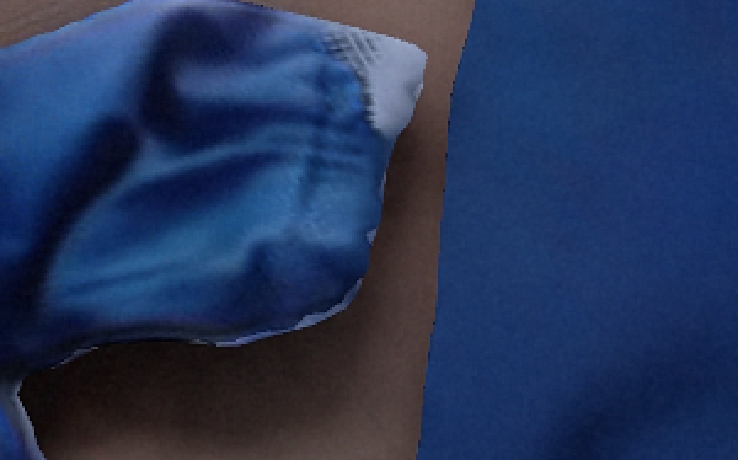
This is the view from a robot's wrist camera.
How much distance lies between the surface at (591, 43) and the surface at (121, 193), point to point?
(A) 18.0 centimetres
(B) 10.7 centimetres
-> A
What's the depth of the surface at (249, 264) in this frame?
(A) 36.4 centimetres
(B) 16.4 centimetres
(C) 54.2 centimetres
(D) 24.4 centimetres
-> A
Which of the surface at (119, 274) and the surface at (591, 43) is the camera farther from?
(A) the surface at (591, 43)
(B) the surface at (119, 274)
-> A
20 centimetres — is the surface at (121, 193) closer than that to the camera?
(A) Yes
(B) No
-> B
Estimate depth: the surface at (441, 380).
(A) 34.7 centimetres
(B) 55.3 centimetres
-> A
